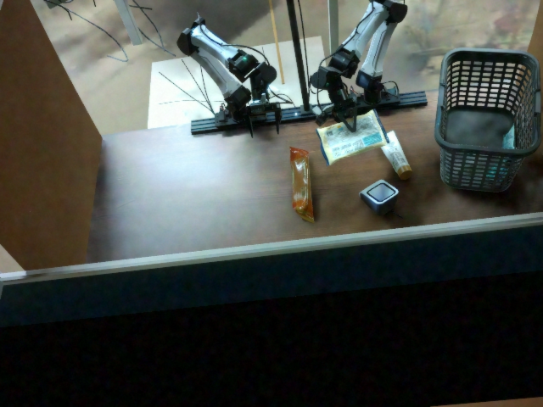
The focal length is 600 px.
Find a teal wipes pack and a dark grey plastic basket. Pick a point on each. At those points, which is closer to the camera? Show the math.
Teal wipes pack: pixel (506, 139), depth ≈ 202.8 cm
Dark grey plastic basket: pixel (461, 147), depth ≈ 177.6 cm
Depths: 177.6 < 202.8
Closer: dark grey plastic basket
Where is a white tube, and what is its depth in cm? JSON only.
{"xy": [397, 153], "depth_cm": 209.1}
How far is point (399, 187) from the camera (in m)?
2.064
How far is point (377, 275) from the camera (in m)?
1.496
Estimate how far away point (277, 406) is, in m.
2.261
